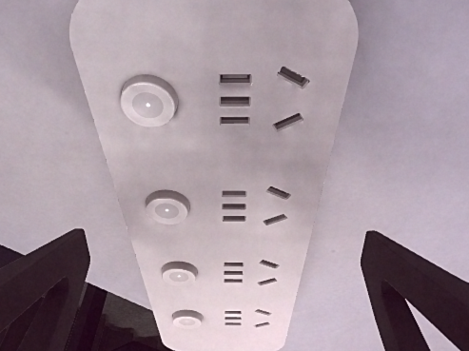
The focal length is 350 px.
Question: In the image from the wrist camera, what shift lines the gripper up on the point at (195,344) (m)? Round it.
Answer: Go 0.02 m to the left and 0.10 m down.

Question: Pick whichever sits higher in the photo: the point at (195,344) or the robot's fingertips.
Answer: In the photo, the robot's fingertips appear higher than the point at (195,344).

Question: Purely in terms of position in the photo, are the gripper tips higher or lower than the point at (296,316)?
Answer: The gripper tips are higher in the photo.

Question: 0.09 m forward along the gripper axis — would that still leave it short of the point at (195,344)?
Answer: nope

